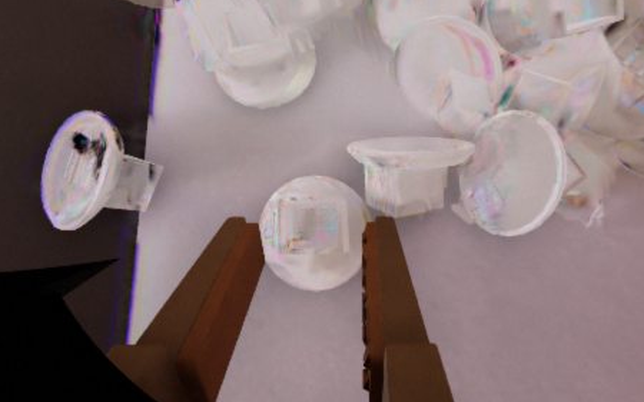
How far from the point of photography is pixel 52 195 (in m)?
0.108

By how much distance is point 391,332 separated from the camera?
52 millimetres

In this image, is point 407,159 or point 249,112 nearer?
point 407,159

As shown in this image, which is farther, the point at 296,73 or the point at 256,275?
the point at 296,73

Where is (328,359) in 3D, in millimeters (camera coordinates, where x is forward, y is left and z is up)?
(101, -3, -46)

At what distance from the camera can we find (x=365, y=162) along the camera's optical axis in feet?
0.271

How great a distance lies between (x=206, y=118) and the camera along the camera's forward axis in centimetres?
11.4

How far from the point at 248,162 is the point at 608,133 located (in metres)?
0.106

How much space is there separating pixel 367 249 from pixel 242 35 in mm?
75

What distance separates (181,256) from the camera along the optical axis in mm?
110

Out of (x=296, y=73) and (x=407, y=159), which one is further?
(x=296, y=73)

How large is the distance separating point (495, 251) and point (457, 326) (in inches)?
0.99

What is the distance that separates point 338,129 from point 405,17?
1.50 inches

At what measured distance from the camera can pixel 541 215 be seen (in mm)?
73

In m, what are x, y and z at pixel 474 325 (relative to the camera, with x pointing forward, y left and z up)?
(0.096, -0.045, -0.036)

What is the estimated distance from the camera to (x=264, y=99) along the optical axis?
108 mm

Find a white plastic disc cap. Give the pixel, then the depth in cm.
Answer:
(286, 79), 10.7 cm

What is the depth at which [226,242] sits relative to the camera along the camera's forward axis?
74 mm
